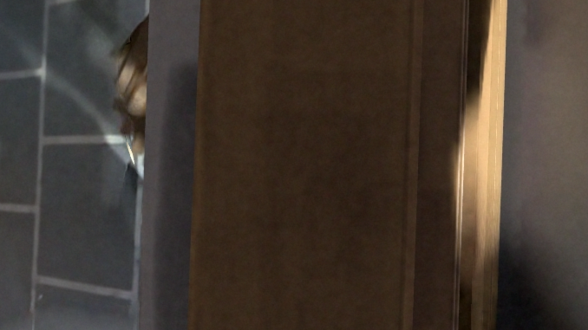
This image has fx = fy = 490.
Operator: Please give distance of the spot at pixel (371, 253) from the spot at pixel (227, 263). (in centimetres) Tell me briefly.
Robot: Roughly 2.9cm in a straight line.
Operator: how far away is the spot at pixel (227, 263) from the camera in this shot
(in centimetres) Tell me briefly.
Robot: Somewhere near 9.8cm.
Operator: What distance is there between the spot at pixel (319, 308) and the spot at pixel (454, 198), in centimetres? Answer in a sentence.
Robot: The distance is about 4.3cm.
